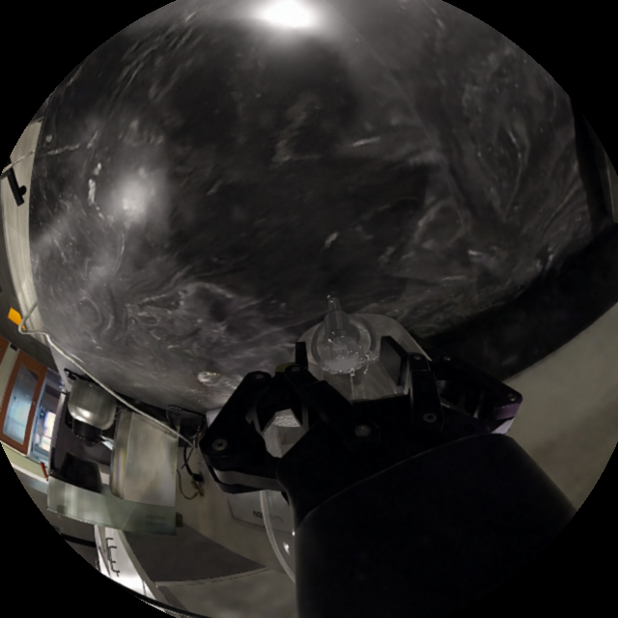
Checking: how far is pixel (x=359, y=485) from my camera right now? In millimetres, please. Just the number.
37

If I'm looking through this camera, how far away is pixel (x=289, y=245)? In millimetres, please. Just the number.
189

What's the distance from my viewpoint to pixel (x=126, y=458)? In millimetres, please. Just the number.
433

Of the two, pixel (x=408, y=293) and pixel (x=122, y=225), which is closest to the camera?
pixel (x=122, y=225)

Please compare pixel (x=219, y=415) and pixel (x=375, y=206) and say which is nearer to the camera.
pixel (x=219, y=415)

